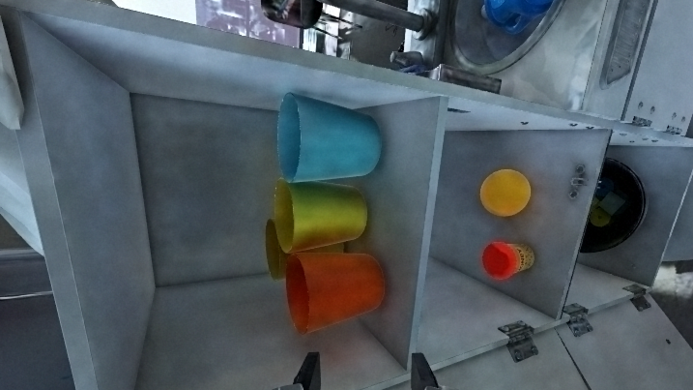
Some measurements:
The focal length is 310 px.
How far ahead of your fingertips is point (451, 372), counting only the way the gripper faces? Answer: 132 millimetres
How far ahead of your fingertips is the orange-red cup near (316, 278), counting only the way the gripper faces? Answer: 96 millimetres
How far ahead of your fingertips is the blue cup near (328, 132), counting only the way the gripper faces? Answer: 105 millimetres
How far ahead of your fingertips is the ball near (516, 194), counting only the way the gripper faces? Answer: 237 millimetres
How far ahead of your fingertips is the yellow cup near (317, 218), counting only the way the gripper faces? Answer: 130 millimetres
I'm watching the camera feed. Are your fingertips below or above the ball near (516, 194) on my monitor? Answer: below
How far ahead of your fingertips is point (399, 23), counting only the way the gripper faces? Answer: 293 millimetres
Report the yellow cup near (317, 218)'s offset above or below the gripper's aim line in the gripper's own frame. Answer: up 72 millimetres
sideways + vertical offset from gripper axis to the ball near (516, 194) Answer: right 187 millimetres / up 93 millimetres
